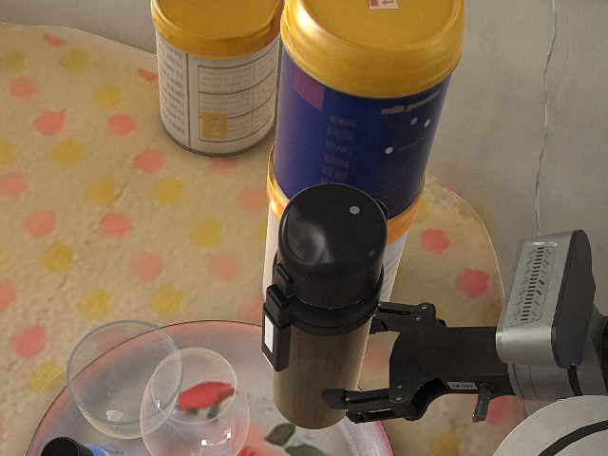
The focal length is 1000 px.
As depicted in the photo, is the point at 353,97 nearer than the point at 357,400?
Yes

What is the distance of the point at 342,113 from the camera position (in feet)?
2.276

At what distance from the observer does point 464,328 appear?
730mm

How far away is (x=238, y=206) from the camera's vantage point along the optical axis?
3.440ft

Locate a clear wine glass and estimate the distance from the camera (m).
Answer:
(186,419), 0.800 m

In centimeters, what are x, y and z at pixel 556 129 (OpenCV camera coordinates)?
(26.0, -10.1, 102.6)

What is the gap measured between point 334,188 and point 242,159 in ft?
1.450

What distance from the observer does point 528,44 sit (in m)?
0.959

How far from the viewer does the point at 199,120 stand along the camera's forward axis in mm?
1039

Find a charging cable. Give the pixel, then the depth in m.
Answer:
(538,224), 0.941 m

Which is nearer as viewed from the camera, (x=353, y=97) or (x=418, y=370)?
(x=353, y=97)

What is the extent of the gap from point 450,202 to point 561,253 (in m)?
0.461

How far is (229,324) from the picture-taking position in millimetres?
930

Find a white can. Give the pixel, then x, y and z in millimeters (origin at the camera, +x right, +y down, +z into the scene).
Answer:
[236,99], at (-69, -131, 1016)

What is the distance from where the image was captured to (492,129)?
106.4cm

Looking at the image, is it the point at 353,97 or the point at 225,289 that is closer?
the point at 353,97

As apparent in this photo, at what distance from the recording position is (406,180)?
2.526ft

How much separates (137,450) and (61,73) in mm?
473

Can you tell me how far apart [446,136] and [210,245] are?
29.2cm

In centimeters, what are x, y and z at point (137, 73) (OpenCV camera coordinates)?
(-19.2, -17.8, 114.8)
